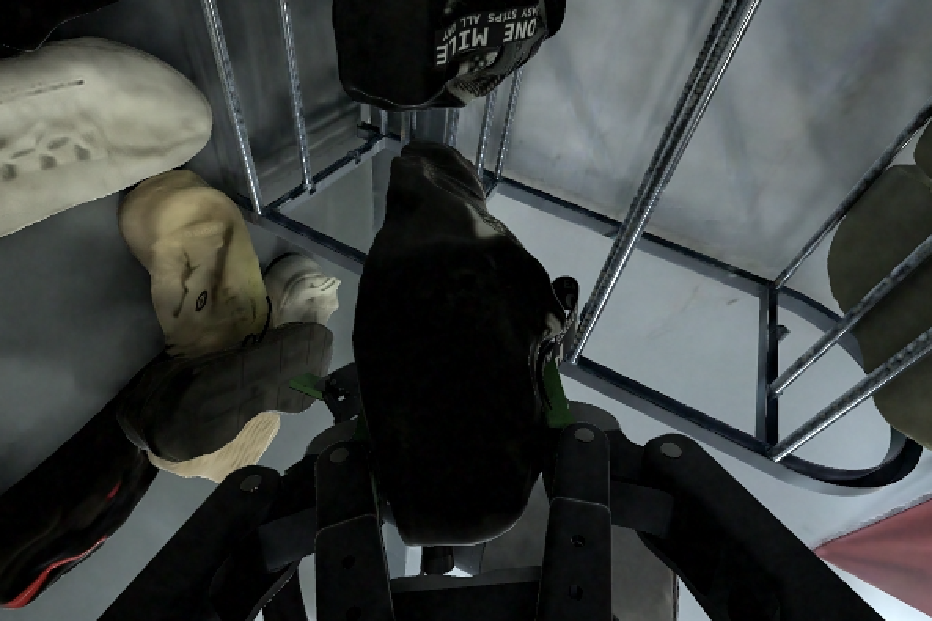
Specify the displacement of the fingertips to the metal shoe rack at <847, 483>, resolved along the gripper's left-right, up-down and forward-back axes.
28.7 centimetres to the right, 19.2 centimetres down and 10.5 centimetres forward, relative to the hand.
how far left right up down to get on the dark shoe at <183, 400>
The offset is 22.8 centimetres to the left and 15.5 centimetres down.
